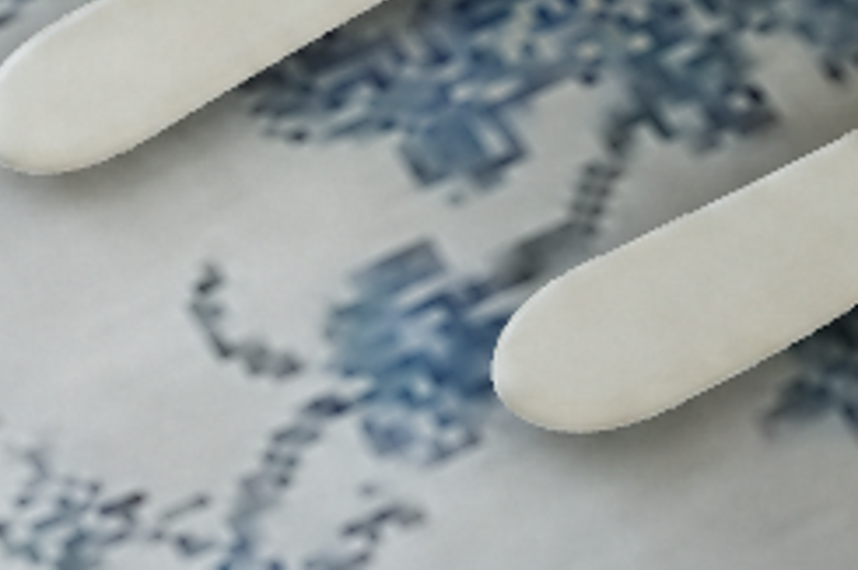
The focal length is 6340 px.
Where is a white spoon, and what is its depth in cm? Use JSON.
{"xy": [754, 271], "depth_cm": 51.2}
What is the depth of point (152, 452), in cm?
51.1
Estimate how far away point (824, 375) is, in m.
0.51
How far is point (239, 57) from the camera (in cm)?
52.5
